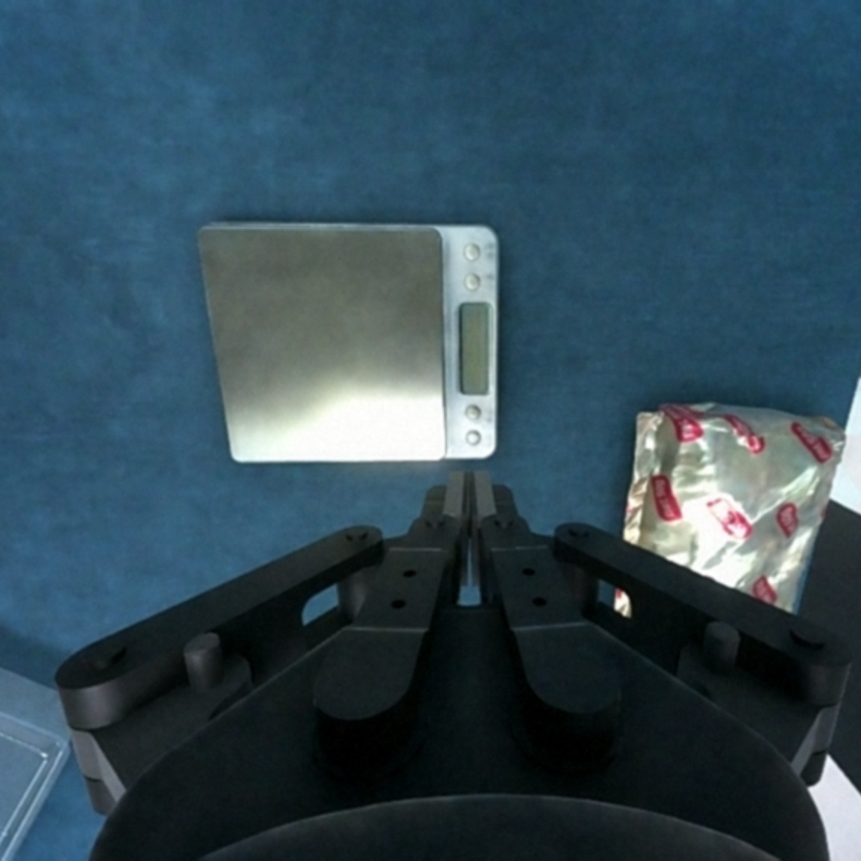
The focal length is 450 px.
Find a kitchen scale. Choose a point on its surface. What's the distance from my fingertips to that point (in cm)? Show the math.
Where the fingertips would meet: at (469, 506), depth ≈ 15.3 cm
Kitchen scale: at (399, 341), depth ≈ 19.3 cm
Forward = object depth - fingertip depth = 19.3 - 15.3 = 4.0 cm
Right of the fingertips ≈ -3.2 cm
Down from the fingertips ≈ -6.3 cm
Total distance = sqrt(forward^2 + right^2 + down^2) = sqrt(4.0^2 + (-3.2)^2 + (-6.3)^2) = 8.1 cm
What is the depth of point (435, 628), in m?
0.077
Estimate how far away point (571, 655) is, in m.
0.061
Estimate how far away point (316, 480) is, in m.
0.226
